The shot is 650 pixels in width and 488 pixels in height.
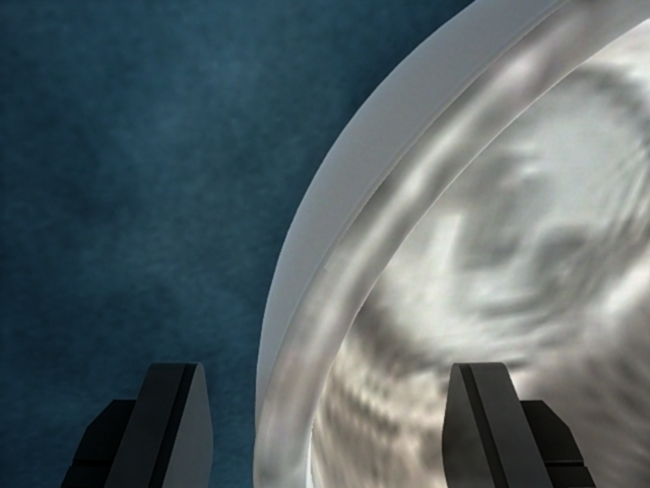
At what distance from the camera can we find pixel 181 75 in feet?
0.315

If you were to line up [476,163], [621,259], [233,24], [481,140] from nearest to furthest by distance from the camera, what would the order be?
1. [481,140]
2. [233,24]
3. [476,163]
4. [621,259]

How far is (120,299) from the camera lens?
113 millimetres

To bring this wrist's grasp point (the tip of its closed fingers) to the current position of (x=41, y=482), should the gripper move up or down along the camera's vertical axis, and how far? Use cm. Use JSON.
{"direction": "down", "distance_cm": 2.2}

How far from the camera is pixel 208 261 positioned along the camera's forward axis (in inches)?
4.53

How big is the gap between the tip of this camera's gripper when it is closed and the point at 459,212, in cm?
5.2

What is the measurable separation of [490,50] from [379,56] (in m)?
0.049

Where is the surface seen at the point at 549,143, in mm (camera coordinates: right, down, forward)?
(43, -19, 119)

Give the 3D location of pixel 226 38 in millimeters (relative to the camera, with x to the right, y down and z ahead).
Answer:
(-15, -32, 95)

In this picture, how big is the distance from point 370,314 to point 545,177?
4.4cm

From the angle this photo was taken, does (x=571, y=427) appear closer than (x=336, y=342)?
No

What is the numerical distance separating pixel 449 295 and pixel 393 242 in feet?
0.245

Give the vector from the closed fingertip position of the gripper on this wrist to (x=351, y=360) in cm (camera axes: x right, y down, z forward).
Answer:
(0.5, -0.4, 3.4)

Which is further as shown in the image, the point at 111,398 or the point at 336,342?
the point at 111,398

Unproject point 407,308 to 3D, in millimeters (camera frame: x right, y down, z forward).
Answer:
(18, 14, 131)

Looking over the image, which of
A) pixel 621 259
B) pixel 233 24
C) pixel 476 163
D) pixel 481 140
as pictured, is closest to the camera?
pixel 481 140

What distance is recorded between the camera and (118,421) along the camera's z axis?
84 millimetres

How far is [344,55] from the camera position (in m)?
0.103

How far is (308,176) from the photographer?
112mm

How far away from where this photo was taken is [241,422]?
0.140 metres

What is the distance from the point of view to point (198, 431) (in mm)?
89

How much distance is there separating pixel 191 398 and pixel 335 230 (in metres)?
0.036

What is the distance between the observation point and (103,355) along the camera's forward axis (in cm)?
11.8

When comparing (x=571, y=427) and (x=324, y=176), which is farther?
(x=571, y=427)

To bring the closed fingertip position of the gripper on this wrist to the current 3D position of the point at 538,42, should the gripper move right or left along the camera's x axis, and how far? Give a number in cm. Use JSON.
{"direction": "right", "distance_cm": 1.8}
